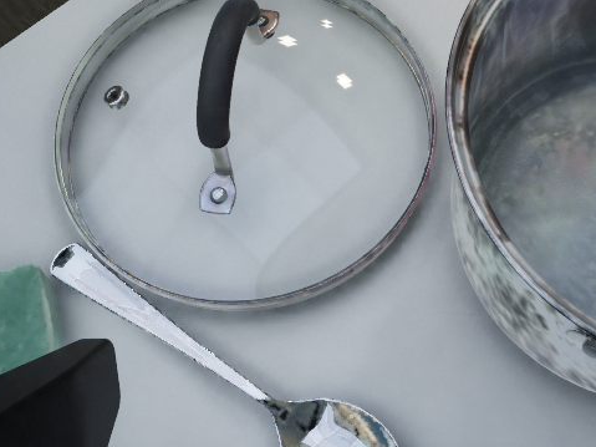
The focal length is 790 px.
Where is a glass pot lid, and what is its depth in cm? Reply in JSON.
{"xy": [219, 166], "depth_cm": 31.1}
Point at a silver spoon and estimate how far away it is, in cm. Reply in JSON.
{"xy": [96, 275], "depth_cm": 32.8}
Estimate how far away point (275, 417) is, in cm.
30.1
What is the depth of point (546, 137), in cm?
34.8
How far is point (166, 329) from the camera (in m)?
0.32
